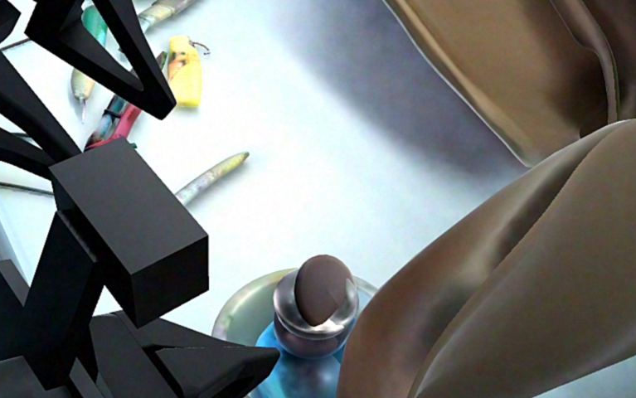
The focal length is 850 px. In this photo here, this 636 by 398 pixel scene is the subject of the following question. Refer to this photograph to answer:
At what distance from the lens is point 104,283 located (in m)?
0.218

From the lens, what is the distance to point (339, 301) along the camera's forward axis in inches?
14.52

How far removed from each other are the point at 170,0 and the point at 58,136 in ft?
1.253

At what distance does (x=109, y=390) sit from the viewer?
26.1 cm

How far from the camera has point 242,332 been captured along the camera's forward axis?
416 mm

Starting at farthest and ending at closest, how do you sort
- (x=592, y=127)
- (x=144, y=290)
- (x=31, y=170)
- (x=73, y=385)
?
(x=592, y=127), (x=31, y=170), (x=73, y=385), (x=144, y=290)

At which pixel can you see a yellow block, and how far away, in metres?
(185,84), 0.607 metres

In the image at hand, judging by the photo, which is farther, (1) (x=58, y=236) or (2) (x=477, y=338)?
(2) (x=477, y=338)

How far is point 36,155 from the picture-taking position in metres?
0.335

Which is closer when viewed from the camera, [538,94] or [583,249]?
[583,249]

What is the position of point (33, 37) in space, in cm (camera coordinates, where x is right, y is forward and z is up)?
(-12.9, 39.0, 7.3)

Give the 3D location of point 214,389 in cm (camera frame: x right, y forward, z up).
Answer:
(-3.5, 28.5, -6.4)

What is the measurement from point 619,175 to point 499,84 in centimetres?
30.4

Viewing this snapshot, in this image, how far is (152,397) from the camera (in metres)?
0.263

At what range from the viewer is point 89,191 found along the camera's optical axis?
220 millimetres

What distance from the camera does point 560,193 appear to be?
0.244 metres

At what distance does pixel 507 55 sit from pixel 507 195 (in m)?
0.353

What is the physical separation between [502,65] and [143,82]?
29.0 centimetres
